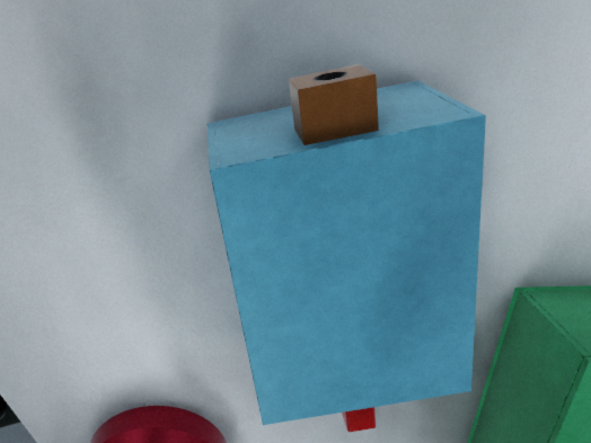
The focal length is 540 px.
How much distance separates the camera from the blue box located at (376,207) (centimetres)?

17.0

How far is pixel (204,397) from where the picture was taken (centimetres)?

26.0

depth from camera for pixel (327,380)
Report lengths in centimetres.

19.6

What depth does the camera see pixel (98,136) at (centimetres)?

20.0

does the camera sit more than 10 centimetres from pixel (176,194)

Yes.

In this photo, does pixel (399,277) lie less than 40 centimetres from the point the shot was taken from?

Yes.

